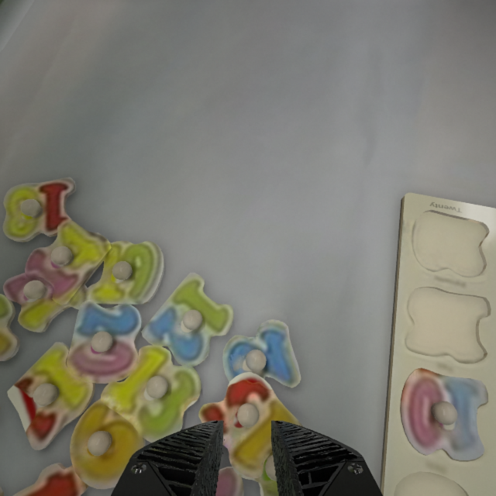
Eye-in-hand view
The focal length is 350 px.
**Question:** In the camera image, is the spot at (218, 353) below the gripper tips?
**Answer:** no

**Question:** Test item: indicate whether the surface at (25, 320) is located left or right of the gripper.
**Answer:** left

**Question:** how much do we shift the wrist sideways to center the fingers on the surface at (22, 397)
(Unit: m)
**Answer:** left 0.127

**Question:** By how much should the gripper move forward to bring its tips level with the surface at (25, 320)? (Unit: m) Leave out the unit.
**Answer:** 0.044

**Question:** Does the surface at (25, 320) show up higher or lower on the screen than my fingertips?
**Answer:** higher

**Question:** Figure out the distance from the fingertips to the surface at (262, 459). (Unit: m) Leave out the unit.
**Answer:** 0.032

